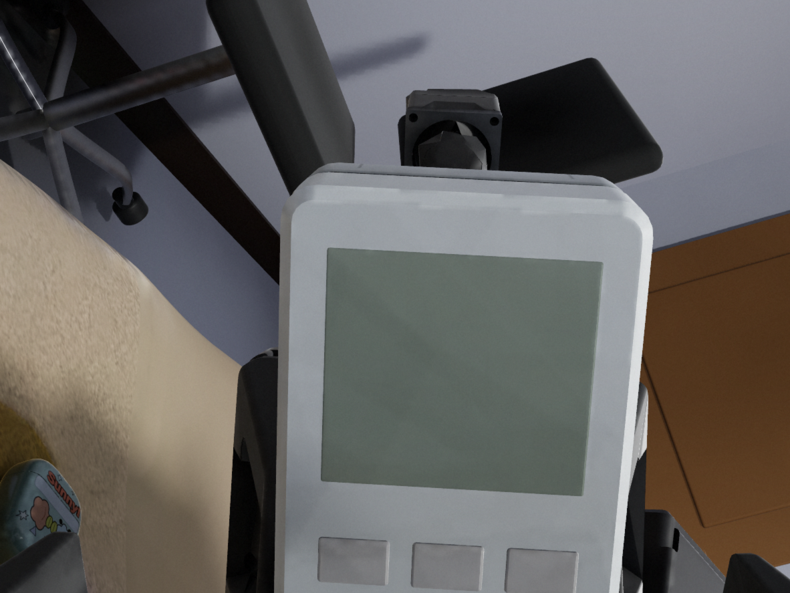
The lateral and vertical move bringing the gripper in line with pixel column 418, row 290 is 2 millimetres to the right and 30 millimetres up.
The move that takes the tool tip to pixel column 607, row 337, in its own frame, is 26 millimetres to the right, 24 millimetres up and 18 millimetres forward.
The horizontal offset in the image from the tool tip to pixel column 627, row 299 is 29 millimetres to the right.
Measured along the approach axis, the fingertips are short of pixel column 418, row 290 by 19 millimetres.
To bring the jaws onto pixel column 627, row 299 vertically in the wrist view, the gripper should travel 29 millimetres up.
